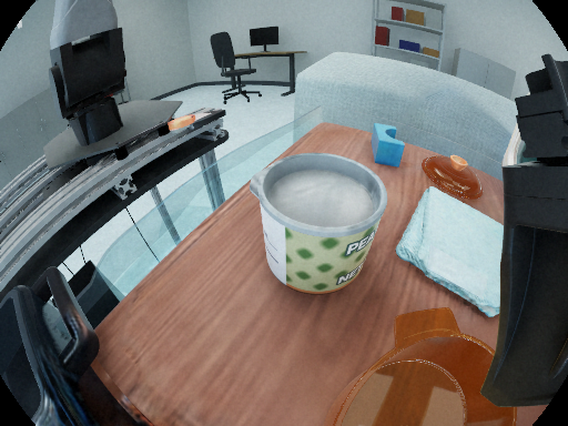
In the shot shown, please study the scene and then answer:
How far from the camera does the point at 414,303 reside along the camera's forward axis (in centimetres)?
11.6

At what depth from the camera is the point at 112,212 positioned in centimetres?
18.2

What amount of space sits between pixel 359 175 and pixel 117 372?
0.623ft

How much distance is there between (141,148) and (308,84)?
0.34 m

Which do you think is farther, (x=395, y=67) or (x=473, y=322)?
(x=395, y=67)

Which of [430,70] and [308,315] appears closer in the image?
[308,315]

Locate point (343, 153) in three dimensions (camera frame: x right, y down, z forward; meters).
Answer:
(0.071, -0.071, 0.257)

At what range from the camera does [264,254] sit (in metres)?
0.15

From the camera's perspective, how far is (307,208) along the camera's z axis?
115 mm

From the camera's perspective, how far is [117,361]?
0.287ft

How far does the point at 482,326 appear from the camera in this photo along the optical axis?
94 mm

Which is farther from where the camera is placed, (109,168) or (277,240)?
(109,168)

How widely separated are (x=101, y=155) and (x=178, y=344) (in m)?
0.21

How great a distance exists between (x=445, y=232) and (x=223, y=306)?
0.17m

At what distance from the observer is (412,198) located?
0.19 metres

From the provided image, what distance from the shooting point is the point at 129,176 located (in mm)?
188

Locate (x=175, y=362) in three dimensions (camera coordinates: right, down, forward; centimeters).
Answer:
(-5.9, 8.1, 9.4)
